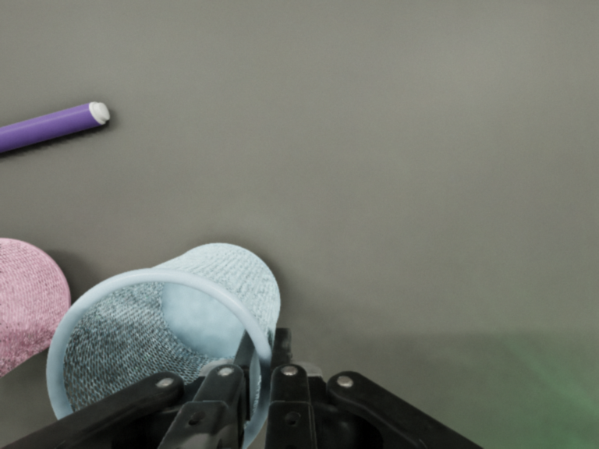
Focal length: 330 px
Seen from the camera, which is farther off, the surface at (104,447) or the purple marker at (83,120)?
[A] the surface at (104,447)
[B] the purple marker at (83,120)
[B]
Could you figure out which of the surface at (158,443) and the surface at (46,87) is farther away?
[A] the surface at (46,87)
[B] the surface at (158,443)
[A]
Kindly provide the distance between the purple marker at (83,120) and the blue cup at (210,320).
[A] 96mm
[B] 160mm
[B]
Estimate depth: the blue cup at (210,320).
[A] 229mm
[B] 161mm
[A]
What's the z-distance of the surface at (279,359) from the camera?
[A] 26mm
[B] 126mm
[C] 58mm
[B]
